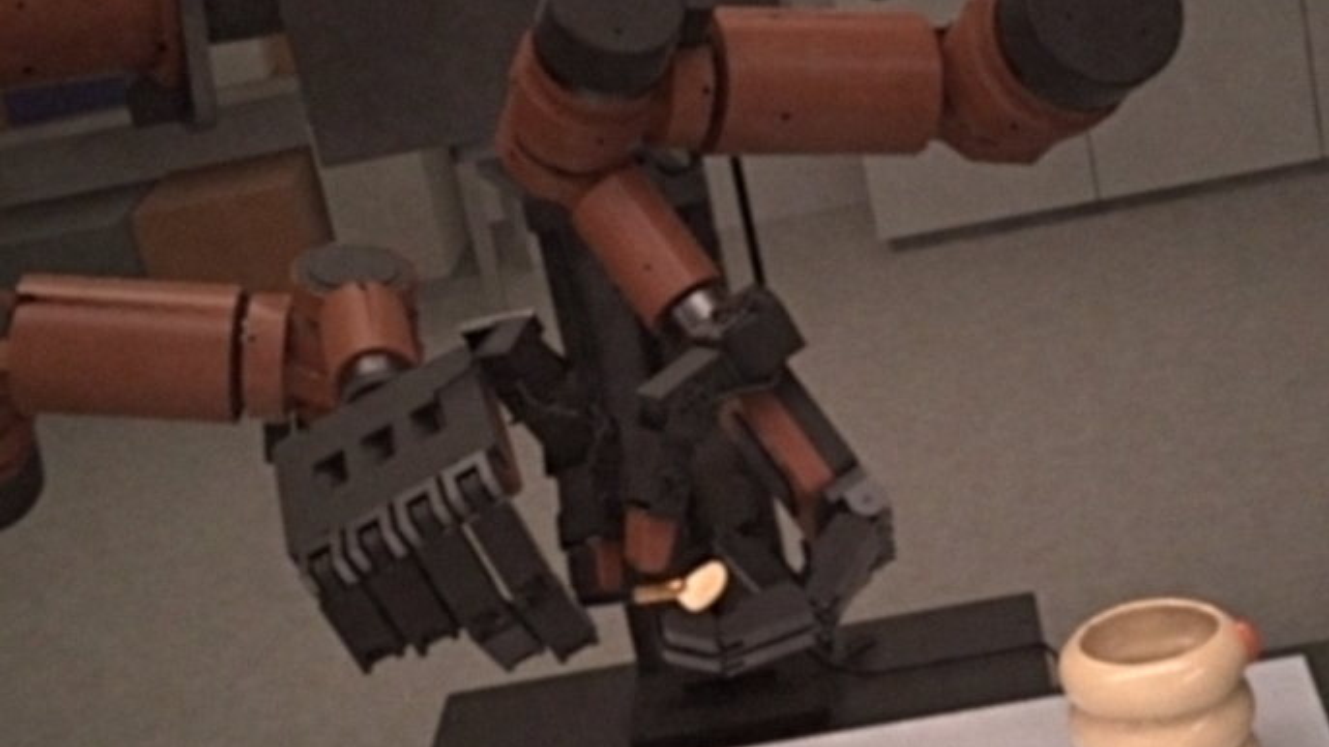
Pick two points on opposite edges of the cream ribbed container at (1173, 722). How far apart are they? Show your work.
True size ≈ 10.3 cm
Opposite edges: (1068, 717), (1255, 707)
Size in the image = √((1255 - 1068)² + (717 - 707)²) = 187 px
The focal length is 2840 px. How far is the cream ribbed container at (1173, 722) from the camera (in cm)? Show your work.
Depth = focal length · true size / size in the image = 2840 · 10.3 / 187 = 156.4 cm
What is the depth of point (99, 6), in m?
1.907
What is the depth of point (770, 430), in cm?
153.6
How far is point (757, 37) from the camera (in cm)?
161.6
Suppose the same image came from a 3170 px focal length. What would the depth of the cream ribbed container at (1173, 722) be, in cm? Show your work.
Depth = focal length · true size / size in the image = 3170 · 10.3 / 187 = 174.6 cm
